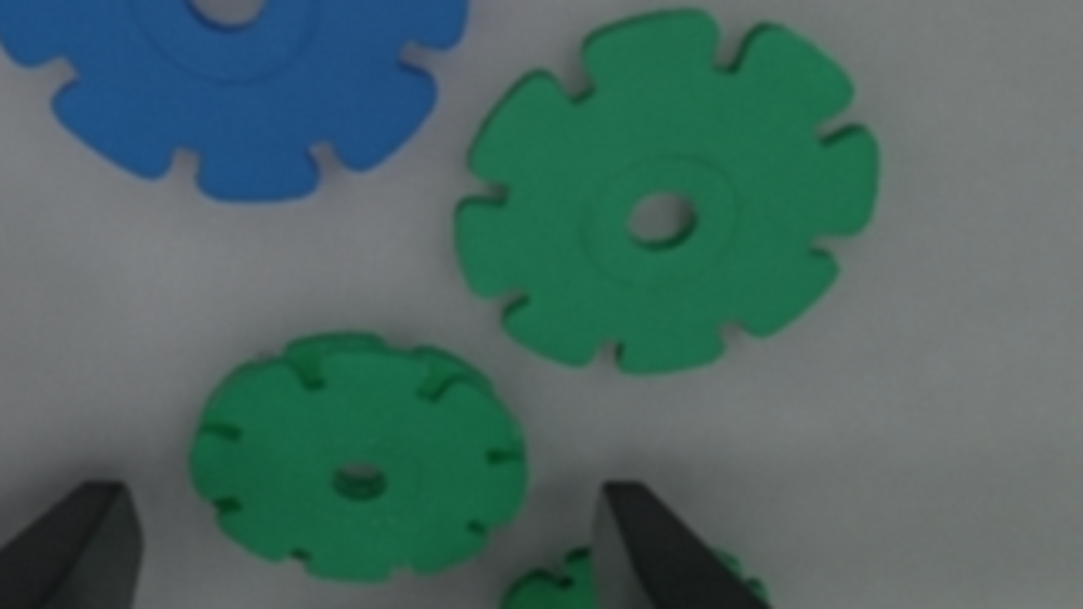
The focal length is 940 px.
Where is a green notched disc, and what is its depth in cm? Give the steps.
Location: (771, 180)
Edge pixels: (464, 281), (843, 110)
Span in the image = sqrt((843 - 464)^2 + (281 - 110)^2) = 416 px
Real span: about 3.1 cm
Distance = focal length * real span / span in the image = 940 * 3.1 / 416 = 7.0 cm
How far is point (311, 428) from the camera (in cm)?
8.8
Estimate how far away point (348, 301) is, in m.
0.083
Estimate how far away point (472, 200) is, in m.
0.075
